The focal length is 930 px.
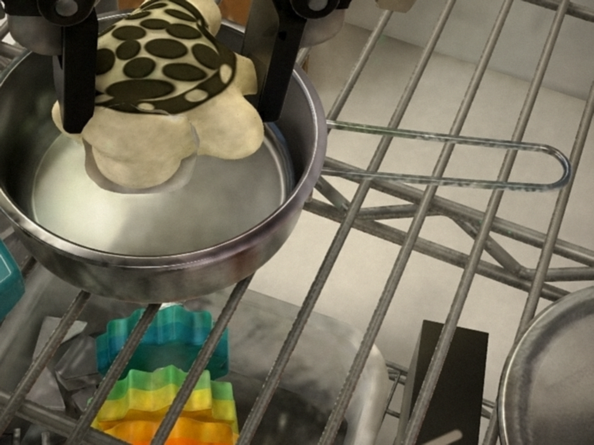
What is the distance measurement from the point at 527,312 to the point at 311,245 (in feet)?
2.948

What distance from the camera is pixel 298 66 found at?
11.09 inches

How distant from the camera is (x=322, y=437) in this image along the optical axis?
244 millimetres

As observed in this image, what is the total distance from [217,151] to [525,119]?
126 mm

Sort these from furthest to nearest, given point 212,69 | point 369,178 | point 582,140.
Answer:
1. point 582,140
2. point 369,178
3. point 212,69

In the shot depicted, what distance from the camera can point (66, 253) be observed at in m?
0.236

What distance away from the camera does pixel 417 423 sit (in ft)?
0.810

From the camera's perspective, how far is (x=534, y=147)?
0.887 ft

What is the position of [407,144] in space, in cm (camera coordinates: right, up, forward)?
(15.3, 10.8, 127.8)

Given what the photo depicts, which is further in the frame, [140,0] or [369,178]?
[140,0]

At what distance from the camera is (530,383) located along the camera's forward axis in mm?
254

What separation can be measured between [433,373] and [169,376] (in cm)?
40.1

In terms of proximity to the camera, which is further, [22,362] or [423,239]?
[22,362]

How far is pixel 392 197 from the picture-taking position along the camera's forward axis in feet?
4.005

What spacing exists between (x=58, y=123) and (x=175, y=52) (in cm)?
3.6

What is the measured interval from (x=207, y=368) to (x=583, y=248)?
44.9cm

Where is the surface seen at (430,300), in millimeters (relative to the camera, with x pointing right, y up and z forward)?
(162, -96, 1130)

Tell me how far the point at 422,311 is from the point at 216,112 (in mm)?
913

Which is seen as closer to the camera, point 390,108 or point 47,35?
point 47,35

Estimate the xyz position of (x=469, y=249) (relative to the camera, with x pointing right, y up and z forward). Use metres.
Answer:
(0.220, -0.034, 1.179)

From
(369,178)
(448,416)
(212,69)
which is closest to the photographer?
(212,69)

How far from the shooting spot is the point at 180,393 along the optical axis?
0.248 metres

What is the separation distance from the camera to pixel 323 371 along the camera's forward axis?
0.815m
